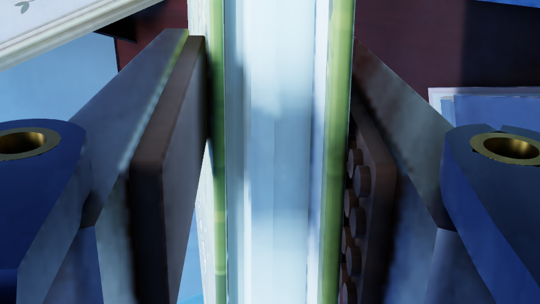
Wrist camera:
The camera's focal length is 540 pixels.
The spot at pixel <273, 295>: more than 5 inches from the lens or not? no
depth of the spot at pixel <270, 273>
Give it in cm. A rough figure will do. approximately 8 centimeters
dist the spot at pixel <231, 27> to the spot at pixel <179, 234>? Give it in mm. approximately 38 millimeters
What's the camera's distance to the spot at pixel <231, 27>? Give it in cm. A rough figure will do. approximately 9 centimeters
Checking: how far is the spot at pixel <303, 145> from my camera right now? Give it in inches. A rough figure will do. approximately 3 inches
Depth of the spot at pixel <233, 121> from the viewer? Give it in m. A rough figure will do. approximately 0.09 meters
